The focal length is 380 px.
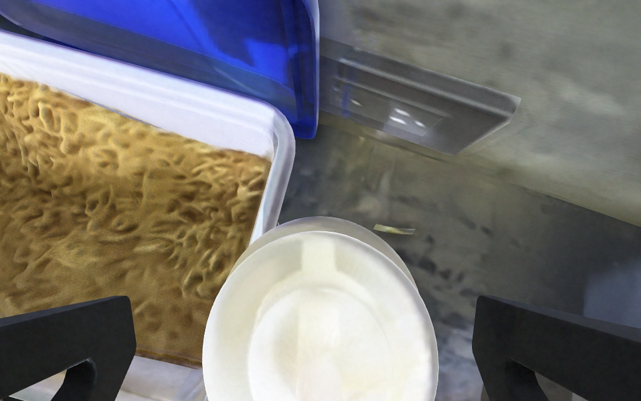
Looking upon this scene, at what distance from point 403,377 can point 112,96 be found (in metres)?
0.228

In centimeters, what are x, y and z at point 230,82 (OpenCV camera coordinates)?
(-6.0, -7.9, 25.2)

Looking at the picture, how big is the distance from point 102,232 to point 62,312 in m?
0.219

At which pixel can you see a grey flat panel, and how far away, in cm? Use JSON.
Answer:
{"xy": [357, 76], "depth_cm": 18.9}

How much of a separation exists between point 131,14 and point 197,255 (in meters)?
0.148

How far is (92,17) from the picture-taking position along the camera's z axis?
230mm

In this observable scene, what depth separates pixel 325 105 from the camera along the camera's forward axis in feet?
0.798

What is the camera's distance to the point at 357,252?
0.083 metres

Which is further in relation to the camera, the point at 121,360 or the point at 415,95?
the point at 415,95

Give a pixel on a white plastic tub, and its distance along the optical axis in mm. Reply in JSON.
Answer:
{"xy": [138, 99], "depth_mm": 221}

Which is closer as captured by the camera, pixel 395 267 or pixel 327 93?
pixel 395 267

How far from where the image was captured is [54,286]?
0.231 m

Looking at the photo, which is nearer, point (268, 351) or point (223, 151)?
point (268, 351)

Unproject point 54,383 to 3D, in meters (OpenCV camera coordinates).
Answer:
(-0.131, 0.091, 0.186)

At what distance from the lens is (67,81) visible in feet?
0.729

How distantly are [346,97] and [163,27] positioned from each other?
0.109m

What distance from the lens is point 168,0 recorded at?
0.579 ft

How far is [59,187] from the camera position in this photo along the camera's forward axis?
0.844 ft

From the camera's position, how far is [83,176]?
252 mm
